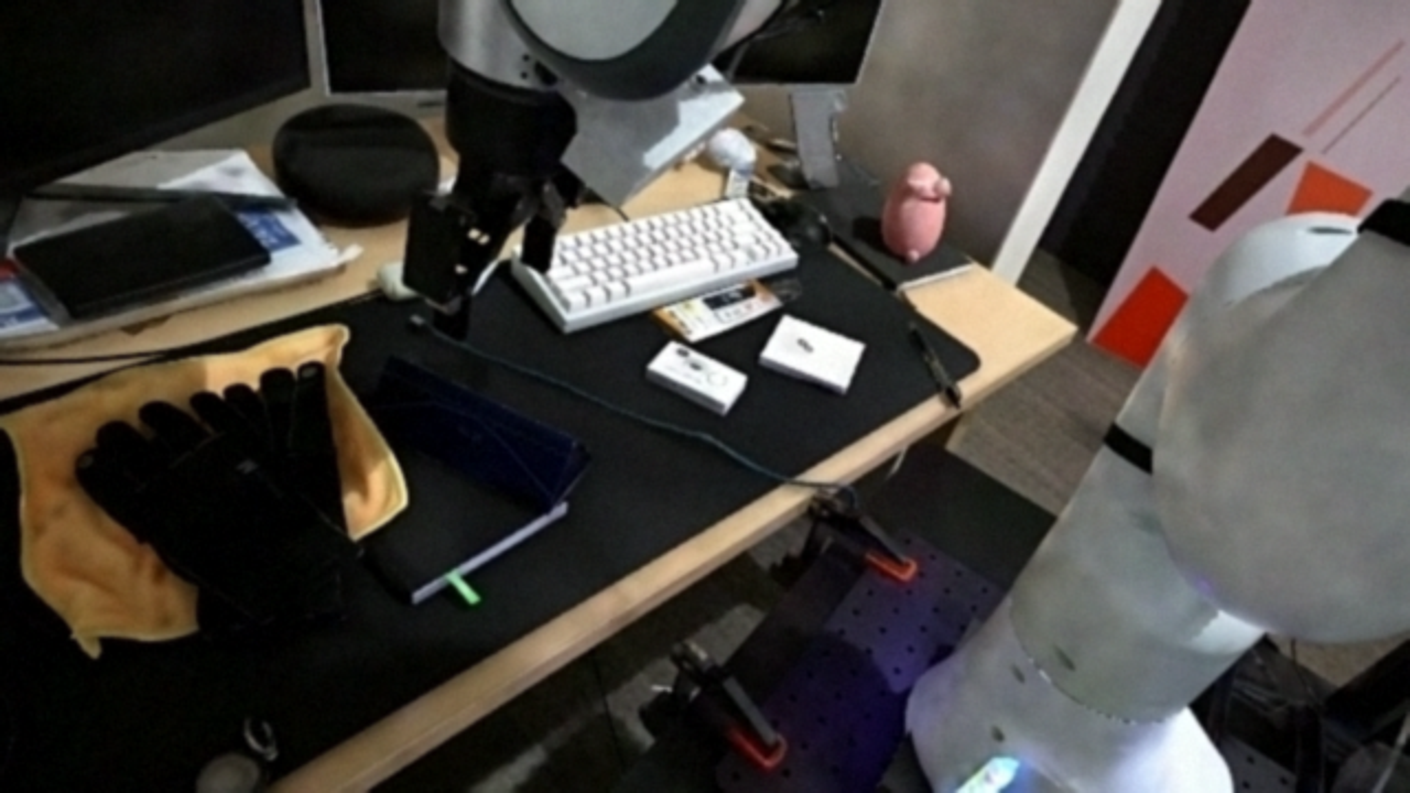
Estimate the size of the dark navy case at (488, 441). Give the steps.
Real size ≈ 17.6 cm
Edge pixels: (377, 387), (574, 483)
Apparent size = √((574 − 377)² + (483 − 387)²) = 219 px
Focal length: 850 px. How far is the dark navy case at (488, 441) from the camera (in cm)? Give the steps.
Depth = focal length × real size ÷ apparent size = 850 × 17.6 ÷ 219 = 68.3 cm
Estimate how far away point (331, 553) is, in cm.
57.6
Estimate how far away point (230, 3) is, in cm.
77.9
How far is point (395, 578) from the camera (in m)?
0.61
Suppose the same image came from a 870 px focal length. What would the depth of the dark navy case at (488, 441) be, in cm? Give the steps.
Depth = focal length × real size ÷ apparent size = 870 × 17.6 ÷ 219 = 69.9 cm
